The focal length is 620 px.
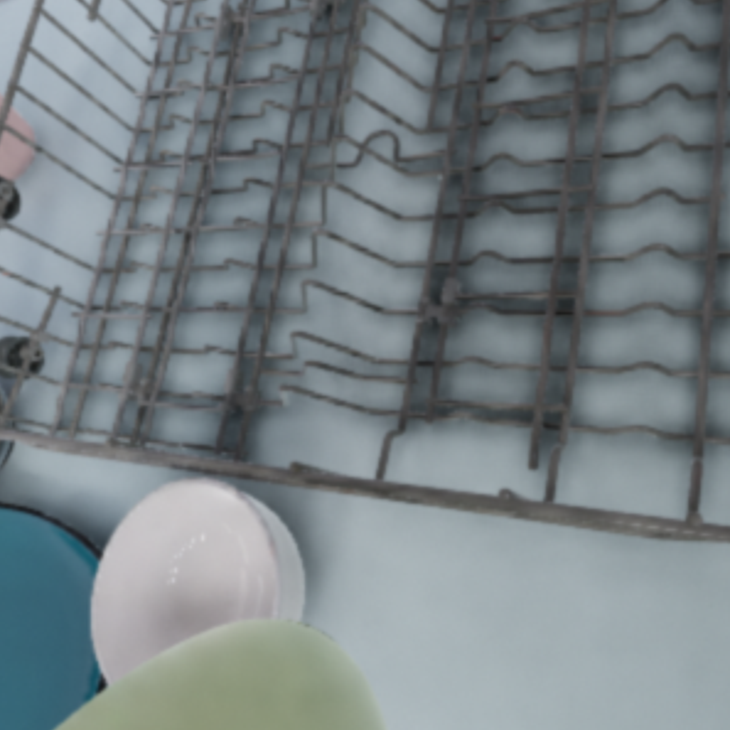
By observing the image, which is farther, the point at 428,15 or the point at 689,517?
the point at 428,15

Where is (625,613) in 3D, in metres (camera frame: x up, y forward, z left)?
(-0.108, 0.253, -0.113)

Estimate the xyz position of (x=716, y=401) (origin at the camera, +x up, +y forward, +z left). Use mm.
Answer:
(-17, 263, -157)

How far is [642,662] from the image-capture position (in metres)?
0.245

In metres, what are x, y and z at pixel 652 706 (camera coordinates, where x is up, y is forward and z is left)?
(-0.141, 0.238, -0.118)

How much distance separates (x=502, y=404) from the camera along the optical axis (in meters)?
0.296

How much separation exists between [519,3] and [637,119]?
0.118 metres

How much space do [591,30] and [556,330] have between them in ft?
0.594

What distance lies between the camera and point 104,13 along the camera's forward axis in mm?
584

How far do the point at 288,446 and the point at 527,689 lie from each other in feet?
0.582

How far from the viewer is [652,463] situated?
0.875 ft

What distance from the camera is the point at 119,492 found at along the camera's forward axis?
403 millimetres

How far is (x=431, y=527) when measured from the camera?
30.4 centimetres

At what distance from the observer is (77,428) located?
1.417 feet

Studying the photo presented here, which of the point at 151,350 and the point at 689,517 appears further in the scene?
the point at 151,350

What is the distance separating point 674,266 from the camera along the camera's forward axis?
289mm

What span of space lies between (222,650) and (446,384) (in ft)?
0.694

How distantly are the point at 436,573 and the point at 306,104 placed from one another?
32.1cm

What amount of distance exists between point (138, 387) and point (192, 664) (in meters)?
0.314

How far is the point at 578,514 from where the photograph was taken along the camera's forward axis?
7.33 inches
